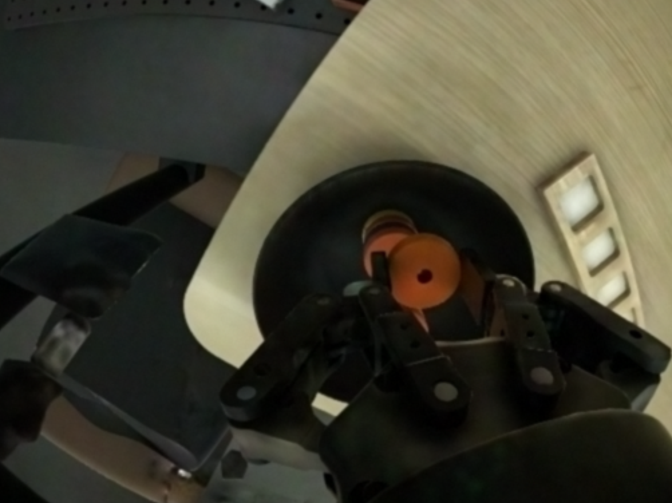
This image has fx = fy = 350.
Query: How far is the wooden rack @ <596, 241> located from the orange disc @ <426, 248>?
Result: 19.2 cm
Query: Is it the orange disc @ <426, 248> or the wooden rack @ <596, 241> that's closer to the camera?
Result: the orange disc
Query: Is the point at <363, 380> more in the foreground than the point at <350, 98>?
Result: no
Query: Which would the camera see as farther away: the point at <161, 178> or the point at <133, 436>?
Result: the point at <133, 436>
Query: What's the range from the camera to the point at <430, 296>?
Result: 16.7 cm
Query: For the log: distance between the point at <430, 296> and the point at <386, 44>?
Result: 15.7 cm
